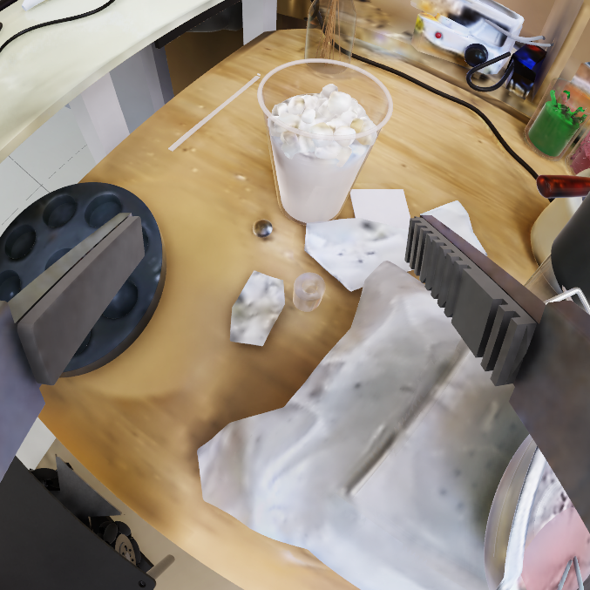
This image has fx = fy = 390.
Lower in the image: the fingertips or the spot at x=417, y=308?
the spot at x=417, y=308

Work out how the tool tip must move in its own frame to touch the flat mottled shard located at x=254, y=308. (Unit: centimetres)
left by 1.7cm; down by 11.6cm; forward by 16.0cm

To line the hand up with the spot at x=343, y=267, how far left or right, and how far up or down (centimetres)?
right by 5.4cm; down by 9.4cm

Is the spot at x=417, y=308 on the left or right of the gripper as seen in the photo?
right

